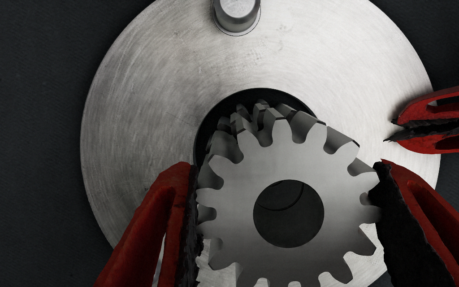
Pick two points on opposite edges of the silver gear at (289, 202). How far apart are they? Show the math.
Actual span ≈ 3.5 cm
Edge pixels: (289, 125), (289, 282)
Span in pixels = 282 - 125 = 157 px
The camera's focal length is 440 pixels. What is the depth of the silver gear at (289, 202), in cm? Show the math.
Distance = focal length · actual span / span in pixels = 440 · 3.5 / 157 = 9.8 cm
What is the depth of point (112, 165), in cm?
16.7
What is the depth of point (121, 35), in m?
0.160
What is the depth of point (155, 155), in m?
0.167
